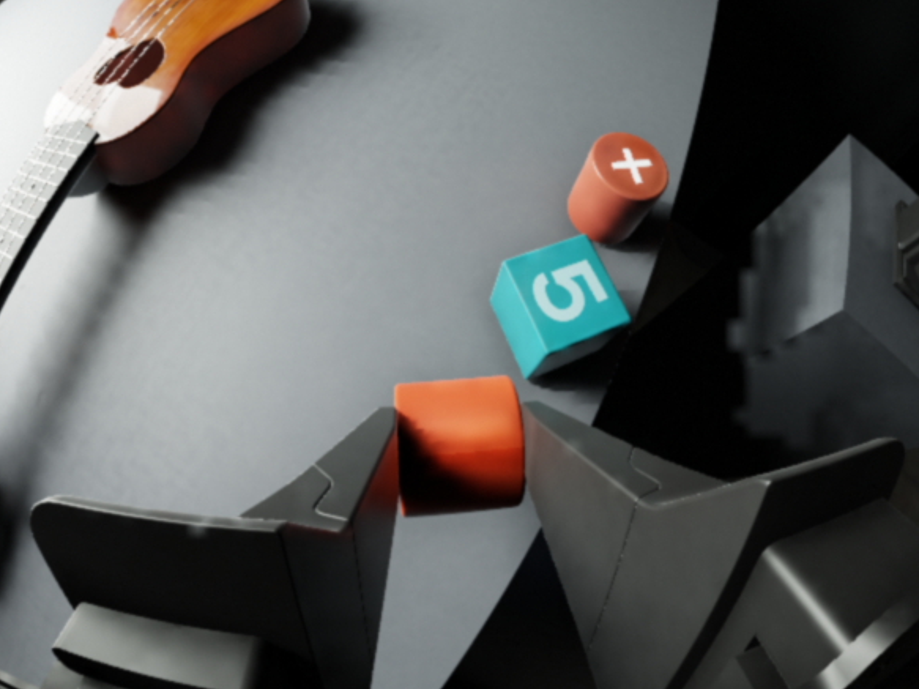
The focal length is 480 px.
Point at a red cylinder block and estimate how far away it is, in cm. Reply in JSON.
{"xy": [483, 429], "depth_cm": 10.2}
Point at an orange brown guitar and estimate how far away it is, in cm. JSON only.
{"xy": [191, 63], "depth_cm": 17.4}
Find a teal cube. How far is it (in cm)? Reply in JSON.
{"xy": [535, 317], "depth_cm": 12.7}
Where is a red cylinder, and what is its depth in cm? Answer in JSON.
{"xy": [595, 204], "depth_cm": 15.3}
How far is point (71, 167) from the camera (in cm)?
15.1
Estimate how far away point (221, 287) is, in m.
0.166
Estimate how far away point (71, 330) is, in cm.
16.1
